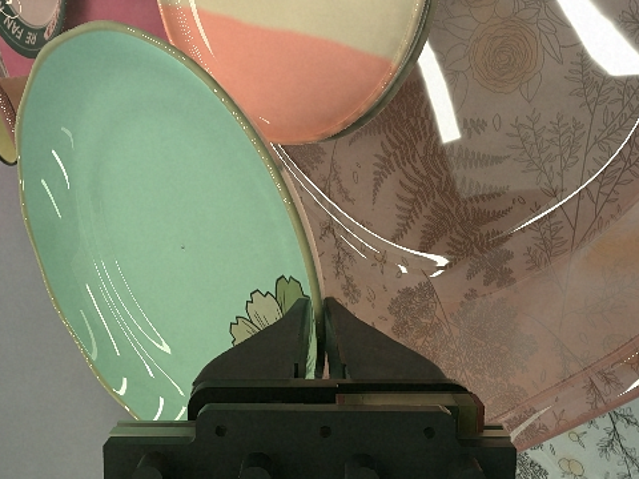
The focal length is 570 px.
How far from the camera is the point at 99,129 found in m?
0.27

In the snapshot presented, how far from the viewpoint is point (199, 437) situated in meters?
0.11

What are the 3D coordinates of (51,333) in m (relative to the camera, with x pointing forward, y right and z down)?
(0.720, -0.345, 0.121)

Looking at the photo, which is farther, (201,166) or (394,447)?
(201,166)

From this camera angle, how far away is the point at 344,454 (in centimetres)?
11.0

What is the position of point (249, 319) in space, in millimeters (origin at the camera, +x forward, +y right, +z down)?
(248, -31, 35)

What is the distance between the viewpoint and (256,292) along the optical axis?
23.9 cm

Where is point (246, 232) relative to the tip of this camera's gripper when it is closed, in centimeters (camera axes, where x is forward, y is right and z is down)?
(2.5, -2.9, -3.9)

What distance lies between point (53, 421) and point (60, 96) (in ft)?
1.90

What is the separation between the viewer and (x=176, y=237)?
260mm

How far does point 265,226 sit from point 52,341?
60.7 cm

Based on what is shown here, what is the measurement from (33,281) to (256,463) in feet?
2.31

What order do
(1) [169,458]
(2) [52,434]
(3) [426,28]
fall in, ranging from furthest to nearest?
(2) [52,434], (3) [426,28], (1) [169,458]

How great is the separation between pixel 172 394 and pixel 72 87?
6.22 inches

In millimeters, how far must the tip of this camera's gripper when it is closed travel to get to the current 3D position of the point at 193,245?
81

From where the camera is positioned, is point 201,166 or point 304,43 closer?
point 201,166

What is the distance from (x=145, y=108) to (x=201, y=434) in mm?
171

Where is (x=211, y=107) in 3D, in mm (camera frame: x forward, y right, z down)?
(212, -41, -50)

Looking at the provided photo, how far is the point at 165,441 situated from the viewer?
110 millimetres

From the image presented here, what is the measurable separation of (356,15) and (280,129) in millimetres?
88

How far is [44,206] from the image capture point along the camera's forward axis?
29.6 cm

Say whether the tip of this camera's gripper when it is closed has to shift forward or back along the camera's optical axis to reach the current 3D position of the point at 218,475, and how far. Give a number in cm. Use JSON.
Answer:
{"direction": "back", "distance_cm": 9.6}

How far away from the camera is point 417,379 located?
0.410 feet

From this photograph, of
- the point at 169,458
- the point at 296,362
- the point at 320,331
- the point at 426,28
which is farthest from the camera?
the point at 426,28

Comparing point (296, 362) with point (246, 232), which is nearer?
point (296, 362)

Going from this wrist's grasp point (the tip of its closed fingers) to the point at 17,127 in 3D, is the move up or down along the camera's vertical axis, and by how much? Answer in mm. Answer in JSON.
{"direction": "up", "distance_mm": 90}

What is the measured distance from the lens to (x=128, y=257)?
0.29 meters
